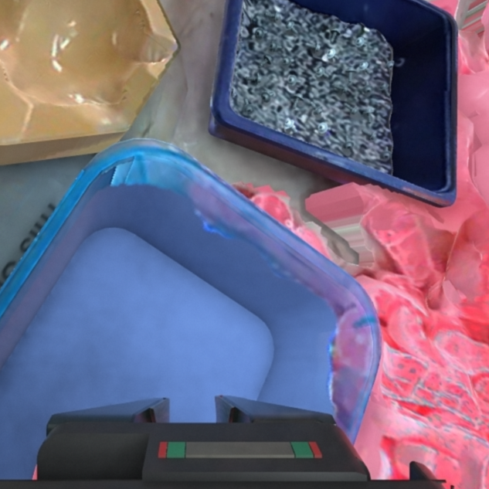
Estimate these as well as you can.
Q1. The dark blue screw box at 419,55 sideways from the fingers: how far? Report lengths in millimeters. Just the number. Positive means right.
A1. +173

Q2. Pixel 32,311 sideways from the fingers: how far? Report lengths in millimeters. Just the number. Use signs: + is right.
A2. -78

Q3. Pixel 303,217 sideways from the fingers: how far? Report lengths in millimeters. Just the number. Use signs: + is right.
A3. +75

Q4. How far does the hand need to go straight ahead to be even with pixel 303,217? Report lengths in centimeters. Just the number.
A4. 13.7

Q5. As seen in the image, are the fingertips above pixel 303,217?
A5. No.

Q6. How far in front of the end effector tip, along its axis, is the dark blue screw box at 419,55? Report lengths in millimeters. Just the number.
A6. 171

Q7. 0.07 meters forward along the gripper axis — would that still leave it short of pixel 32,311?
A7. No.

